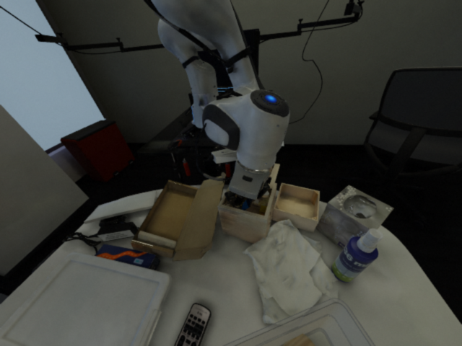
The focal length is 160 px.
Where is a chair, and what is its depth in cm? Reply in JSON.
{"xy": [415, 137], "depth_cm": 92.2}
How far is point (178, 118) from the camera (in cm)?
104.0
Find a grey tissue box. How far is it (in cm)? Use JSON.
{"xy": [346, 212], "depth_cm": 41.9}
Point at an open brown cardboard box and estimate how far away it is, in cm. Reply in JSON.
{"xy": [174, 208], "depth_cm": 61.7}
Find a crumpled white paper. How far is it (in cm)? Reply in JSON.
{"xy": [284, 250], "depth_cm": 46.7}
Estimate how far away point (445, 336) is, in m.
0.33
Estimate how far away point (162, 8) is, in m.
0.26
